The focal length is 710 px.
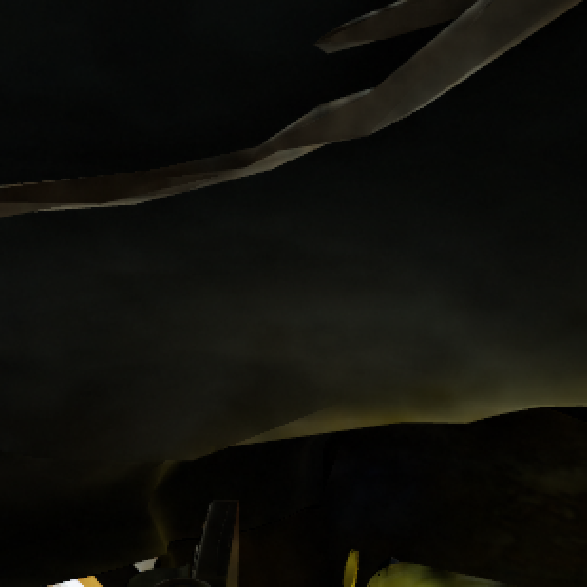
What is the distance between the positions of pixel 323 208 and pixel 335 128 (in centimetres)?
2.7

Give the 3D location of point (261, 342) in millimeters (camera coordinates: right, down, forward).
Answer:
(-8, 12, 171)

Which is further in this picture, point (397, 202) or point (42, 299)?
point (42, 299)

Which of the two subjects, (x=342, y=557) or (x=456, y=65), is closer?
(x=456, y=65)

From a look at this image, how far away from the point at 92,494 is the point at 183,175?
0.193 metres

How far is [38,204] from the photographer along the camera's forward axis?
0.274 feet

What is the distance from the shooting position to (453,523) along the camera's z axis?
371mm

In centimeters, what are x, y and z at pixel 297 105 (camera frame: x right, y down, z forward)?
(0.0, -2.1, 8.1)

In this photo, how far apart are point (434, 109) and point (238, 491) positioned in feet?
1.015

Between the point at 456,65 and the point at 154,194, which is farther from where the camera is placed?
the point at 154,194

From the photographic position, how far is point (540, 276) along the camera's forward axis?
4.71 inches

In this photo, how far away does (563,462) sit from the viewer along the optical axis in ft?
1.189

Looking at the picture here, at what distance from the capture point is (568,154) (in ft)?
0.299

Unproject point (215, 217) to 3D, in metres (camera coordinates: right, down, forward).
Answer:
(-0.011, -0.010, 0.100)

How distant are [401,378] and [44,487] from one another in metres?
0.116

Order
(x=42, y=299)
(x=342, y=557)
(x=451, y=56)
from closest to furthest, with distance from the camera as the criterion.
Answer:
(x=451, y=56) < (x=42, y=299) < (x=342, y=557)

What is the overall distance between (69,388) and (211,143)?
3.75 inches

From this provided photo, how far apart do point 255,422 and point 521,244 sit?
0.452ft

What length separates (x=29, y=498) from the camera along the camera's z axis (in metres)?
0.215

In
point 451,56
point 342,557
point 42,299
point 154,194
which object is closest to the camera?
point 451,56

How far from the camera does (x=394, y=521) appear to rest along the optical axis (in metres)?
0.395

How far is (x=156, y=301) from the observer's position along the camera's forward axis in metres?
0.138

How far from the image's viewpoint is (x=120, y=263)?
117mm
